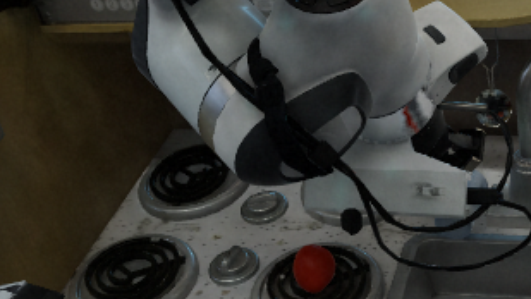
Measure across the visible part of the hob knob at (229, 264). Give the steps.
Real size ≈ 3.5 cm
Endpoints: (220, 274), (244, 251)
Size in pixels = √((244 - 220)² + (274 - 251)²) = 33 px
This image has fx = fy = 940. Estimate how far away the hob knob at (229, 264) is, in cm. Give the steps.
Distance = focal length · real size / size in pixels = 940 · 3.5 / 33 = 99.7 cm
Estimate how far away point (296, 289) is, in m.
0.921
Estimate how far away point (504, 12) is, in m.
0.841
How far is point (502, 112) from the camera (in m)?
1.013
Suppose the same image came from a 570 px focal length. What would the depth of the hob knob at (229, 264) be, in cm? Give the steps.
Distance = focal length · real size / size in pixels = 570 · 3.5 / 33 = 60.5 cm
